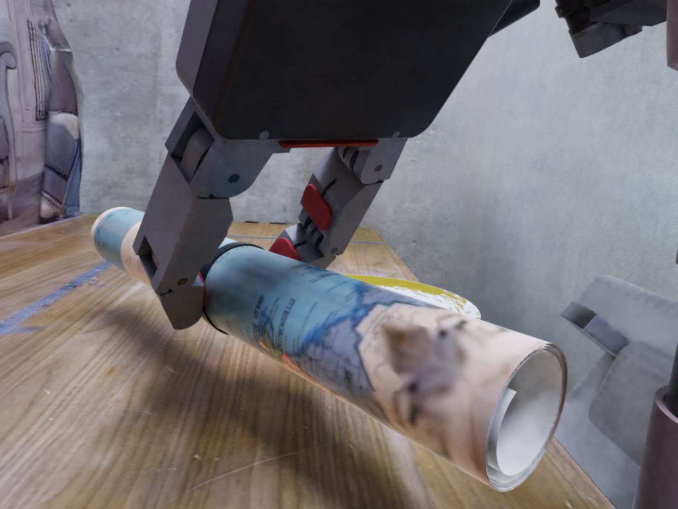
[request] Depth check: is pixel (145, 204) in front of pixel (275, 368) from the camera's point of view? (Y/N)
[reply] N
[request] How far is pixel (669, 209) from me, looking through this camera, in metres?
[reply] Around 1.34 m
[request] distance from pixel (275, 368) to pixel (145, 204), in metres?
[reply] Around 0.97 m
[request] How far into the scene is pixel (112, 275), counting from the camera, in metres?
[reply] Around 0.70 m
